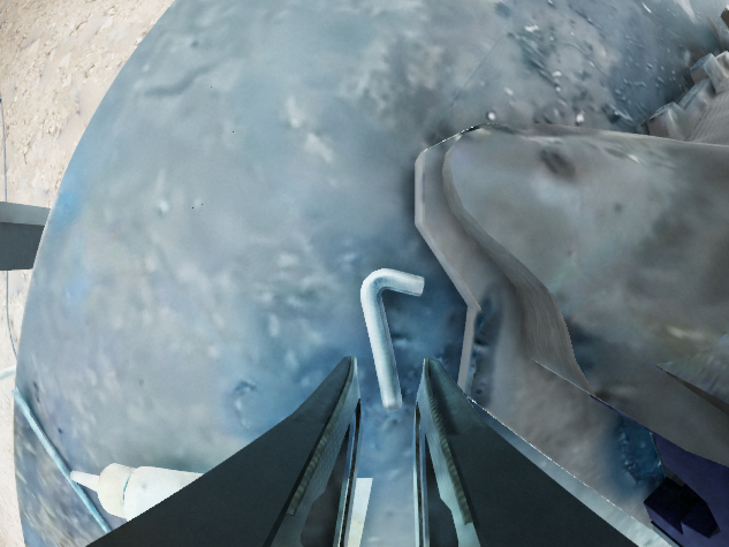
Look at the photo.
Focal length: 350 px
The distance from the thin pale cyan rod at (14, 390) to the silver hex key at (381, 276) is 19.1 cm.
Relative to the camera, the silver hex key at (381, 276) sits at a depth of 10.1 cm.
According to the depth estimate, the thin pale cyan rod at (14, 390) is 10.3 cm from the camera.
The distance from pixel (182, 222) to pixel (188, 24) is 8.1 cm.
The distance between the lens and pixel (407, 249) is 10.7 cm.
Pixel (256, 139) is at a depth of 10.3 cm.
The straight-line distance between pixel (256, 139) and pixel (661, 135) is 15.9 cm.
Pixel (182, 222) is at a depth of 10.4 cm.
